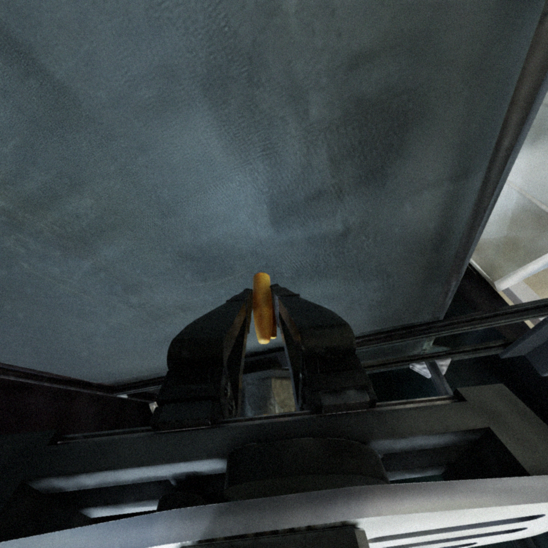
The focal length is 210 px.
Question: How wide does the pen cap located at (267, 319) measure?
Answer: 1.4 cm

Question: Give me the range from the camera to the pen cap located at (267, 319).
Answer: 13.1 cm

